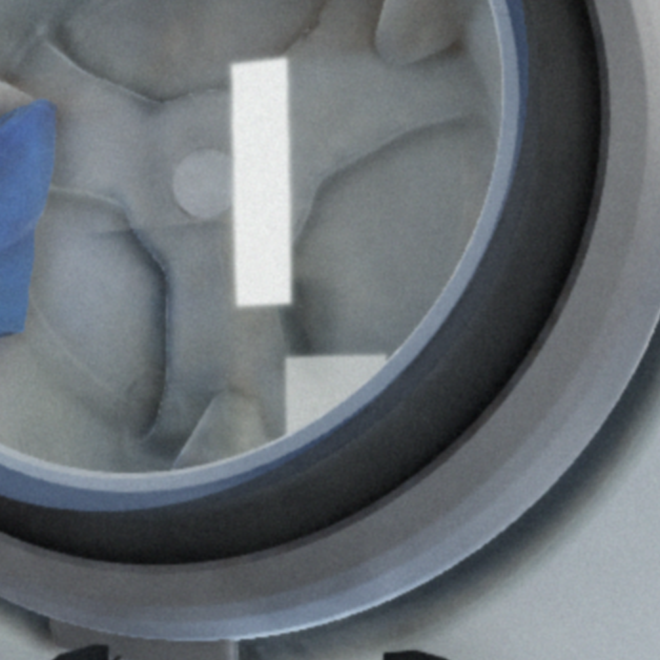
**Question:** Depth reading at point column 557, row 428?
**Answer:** The estimated depth of point column 557, row 428 from the camera is 97mm.

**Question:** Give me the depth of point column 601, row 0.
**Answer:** Relative to the camera, point column 601, row 0 sits at a depth of 86mm.

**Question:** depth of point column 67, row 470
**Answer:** Relative to the camera, point column 67, row 470 sits at a depth of 112mm.

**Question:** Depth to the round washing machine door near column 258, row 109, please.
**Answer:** The camera depth at the round washing machine door near column 258, row 109 is 100mm.

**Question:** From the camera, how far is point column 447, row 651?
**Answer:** The depth of point column 447, row 651 is 114mm.

